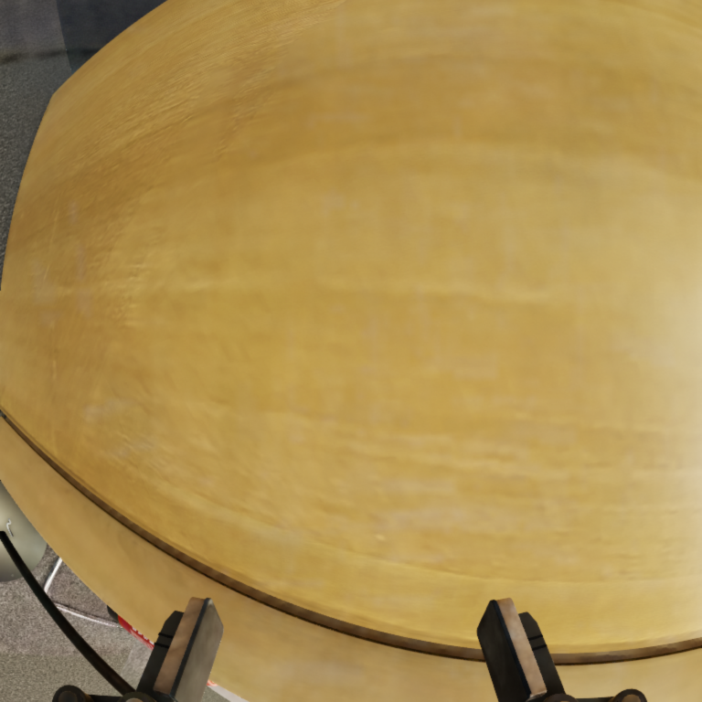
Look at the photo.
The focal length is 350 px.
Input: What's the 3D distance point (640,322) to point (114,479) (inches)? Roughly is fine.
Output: Around 23 in
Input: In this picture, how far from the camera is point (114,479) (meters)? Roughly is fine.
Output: Around 0.37 m
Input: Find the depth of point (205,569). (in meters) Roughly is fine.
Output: Around 0.35 m
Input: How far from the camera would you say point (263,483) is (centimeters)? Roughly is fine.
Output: Around 29 cm
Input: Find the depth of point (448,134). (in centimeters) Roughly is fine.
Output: Around 23 cm
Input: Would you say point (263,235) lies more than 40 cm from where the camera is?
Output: Nope
